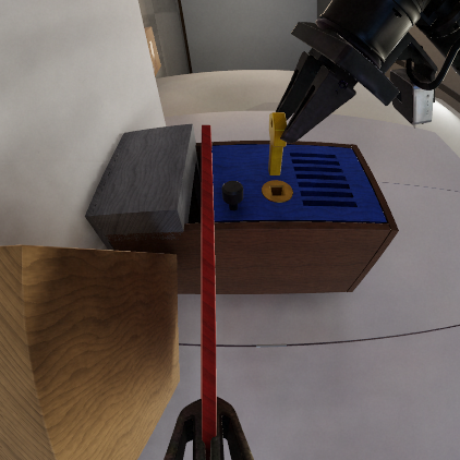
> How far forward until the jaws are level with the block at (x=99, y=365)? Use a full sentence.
The axial distance from the jaws to the block at (x=99, y=365) is 36 mm.
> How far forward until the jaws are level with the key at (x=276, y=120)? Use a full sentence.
The axial distance from the jaws to the key at (x=276, y=120) is 146 mm.
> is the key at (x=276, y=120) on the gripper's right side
yep
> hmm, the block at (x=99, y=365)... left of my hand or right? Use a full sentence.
To grasp the block at (x=99, y=365), the jaws have to slide left.
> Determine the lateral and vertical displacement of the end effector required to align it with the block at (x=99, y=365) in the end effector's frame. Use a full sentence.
The alignment correction needed for the block at (x=99, y=365) in the gripper's frame is 52 mm to the left and 11 mm down.
